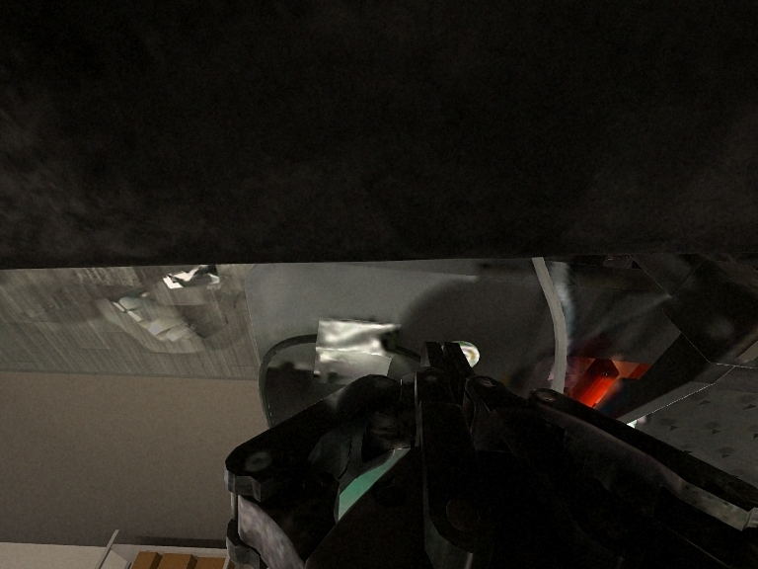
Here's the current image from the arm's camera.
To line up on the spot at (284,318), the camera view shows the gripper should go up.
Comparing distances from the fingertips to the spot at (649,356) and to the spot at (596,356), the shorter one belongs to the spot at (596,356).
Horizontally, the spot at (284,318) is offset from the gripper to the left.
